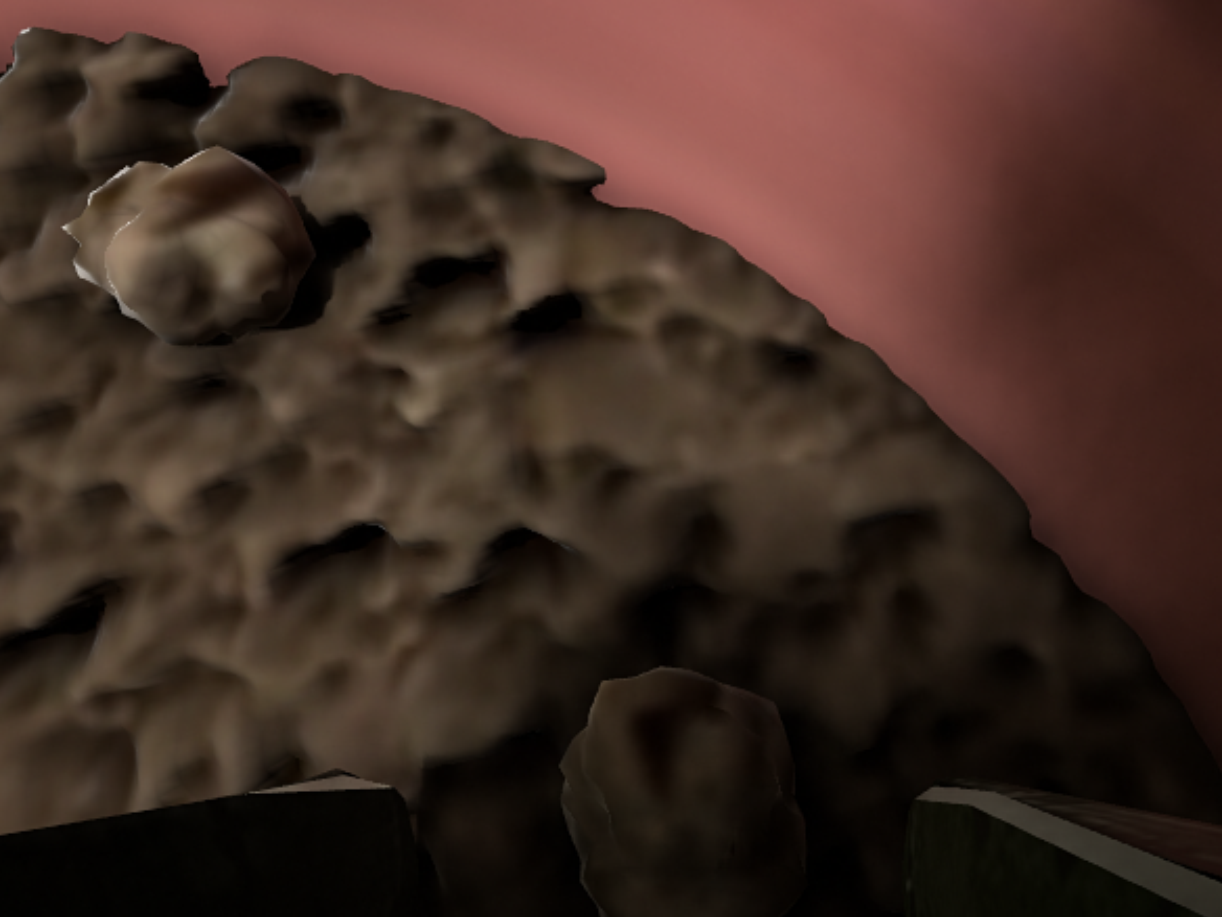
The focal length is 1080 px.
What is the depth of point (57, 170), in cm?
11.9
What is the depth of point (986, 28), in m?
0.079
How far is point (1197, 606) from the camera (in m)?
0.089
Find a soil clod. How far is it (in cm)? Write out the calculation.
Location: (725, 859)
Endpoints: (577, 851), (792, 797)
Size in the image = sqrt((792 - 577)^2 + (851 - 797)^2) = 222 px
Real size ≈ 1.8 cm
Distance = focal length * real size / size in the image = 1080 * 1.8 / 222 = 8.8 cm
